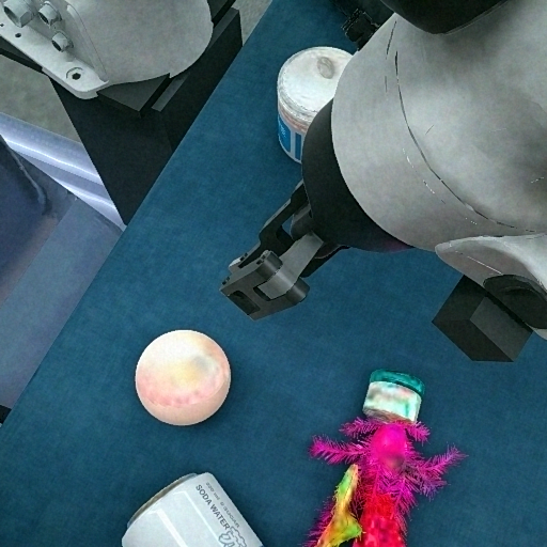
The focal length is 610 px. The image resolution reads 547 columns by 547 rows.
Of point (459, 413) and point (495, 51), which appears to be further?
point (459, 413)

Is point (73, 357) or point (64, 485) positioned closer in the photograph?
point (64, 485)

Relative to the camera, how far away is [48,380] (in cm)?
44.2

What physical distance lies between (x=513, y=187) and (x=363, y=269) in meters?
0.313

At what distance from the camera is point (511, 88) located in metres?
0.136

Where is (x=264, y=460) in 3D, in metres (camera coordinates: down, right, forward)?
(0.129, -0.006, 0.415)

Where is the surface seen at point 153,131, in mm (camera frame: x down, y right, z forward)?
(-136, -116, 584)

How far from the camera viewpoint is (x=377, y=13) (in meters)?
0.545

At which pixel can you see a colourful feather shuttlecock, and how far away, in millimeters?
[387,389], 397 millimeters

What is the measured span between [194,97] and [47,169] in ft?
1.438

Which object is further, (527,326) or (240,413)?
(240,413)

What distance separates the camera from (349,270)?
0.472 m

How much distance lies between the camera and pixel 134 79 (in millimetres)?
542

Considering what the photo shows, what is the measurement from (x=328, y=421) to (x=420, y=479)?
0.072m

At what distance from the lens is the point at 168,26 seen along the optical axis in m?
0.517

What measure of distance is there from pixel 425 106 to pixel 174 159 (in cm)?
38.1

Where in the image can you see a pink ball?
(178, 362)

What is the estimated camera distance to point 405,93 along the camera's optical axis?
6.64 inches

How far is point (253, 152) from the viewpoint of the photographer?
0.520m
